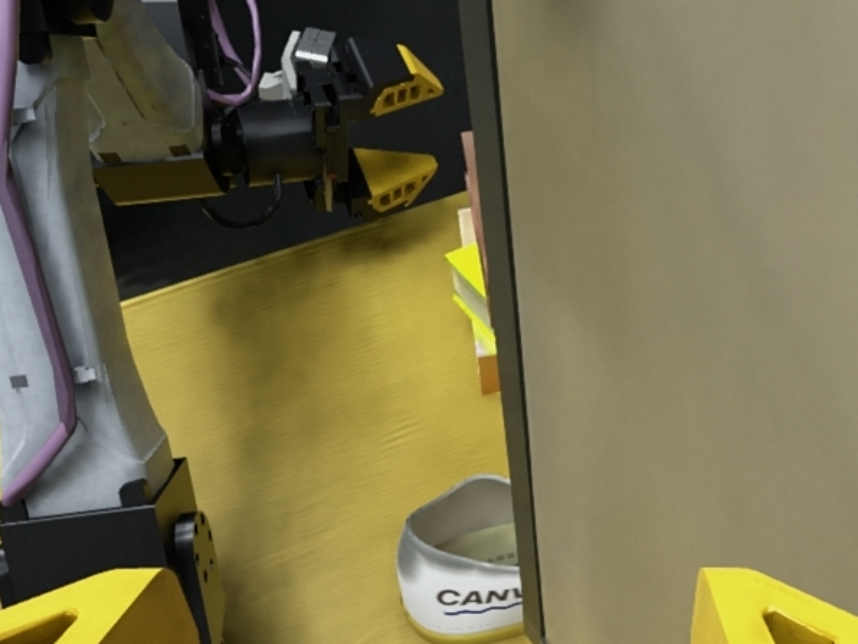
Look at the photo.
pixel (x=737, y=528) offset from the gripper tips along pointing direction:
10.4 cm
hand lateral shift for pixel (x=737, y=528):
5.1 cm to the right
